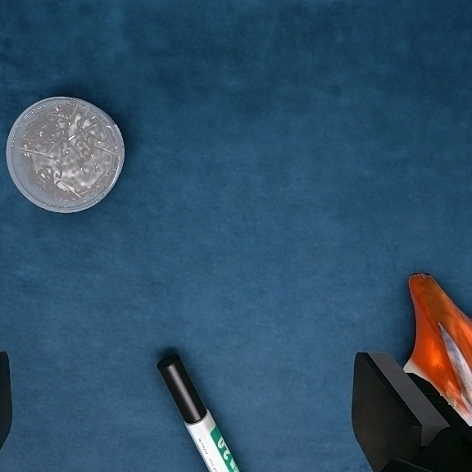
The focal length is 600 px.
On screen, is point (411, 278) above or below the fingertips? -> Point (411, 278) appears above the fingertips in the camera image.
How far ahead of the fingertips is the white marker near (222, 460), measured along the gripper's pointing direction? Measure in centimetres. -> 17cm ahead.
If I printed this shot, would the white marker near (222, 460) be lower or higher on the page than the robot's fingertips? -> The white marker near (222, 460) is lower in the shot.
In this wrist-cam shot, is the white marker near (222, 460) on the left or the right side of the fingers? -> From what I can see, right.
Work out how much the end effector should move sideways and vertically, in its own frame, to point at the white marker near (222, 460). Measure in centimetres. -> You'd move 3cm to the right and 13cm down.
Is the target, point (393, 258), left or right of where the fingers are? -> Right for point (393, 258).
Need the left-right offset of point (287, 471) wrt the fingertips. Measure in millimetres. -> Roughly 66mm to the right.
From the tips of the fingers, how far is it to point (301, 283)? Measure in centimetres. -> It measures 20cm.
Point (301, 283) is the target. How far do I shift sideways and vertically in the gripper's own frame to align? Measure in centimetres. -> The gripper should go 7cm to the right and 3cm down.
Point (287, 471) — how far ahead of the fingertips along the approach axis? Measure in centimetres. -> About 19cm, forward only.
